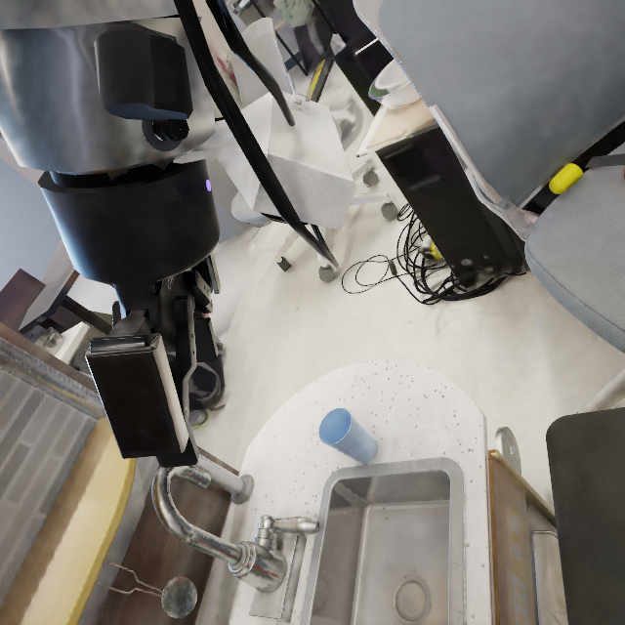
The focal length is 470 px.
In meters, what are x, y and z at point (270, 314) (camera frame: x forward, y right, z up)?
(2.128, -0.188, -0.011)

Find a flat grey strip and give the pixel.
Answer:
[601, 163]

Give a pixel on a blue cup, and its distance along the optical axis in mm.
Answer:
(360, 443), 555 mm

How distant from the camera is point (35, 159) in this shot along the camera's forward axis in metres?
0.176

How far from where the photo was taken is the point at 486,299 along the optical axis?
137.1 cm

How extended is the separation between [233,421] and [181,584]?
1286 millimetres

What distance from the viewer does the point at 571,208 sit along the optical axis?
30.33 inches

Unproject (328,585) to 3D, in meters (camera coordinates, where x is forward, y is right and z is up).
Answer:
(0.532, 0.018, -0.309)

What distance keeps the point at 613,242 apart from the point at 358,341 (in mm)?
1009

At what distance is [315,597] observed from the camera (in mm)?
514

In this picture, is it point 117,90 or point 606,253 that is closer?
point 117,90

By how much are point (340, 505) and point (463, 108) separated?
557 millimetres

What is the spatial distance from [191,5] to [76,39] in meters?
0.068

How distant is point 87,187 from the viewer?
19.2 cm

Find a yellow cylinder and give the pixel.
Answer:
(556, 187)

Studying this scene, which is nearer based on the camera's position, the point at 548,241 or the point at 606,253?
the point at 606,253

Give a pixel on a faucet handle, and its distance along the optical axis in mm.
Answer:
(269, 524), 552 mm

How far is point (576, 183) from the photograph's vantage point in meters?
0.806

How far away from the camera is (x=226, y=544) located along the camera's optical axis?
499mm

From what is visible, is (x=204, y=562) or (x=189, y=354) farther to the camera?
(x=204, y=562)

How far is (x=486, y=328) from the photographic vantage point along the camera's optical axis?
1.307m
